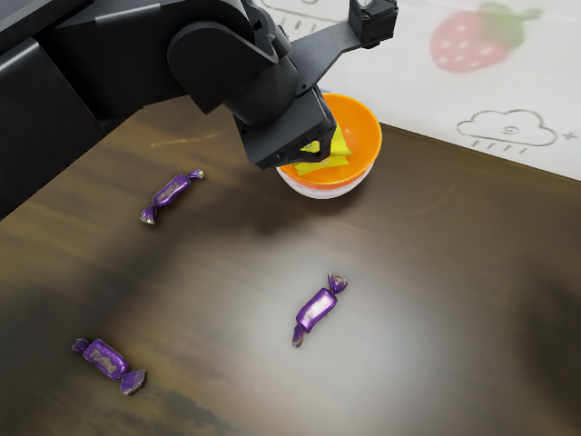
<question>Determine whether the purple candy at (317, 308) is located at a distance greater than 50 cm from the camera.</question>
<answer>nope</answer>
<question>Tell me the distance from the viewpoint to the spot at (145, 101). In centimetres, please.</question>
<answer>20.6 cm</answer>
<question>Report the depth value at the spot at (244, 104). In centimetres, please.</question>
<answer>23.7 cm</answer>
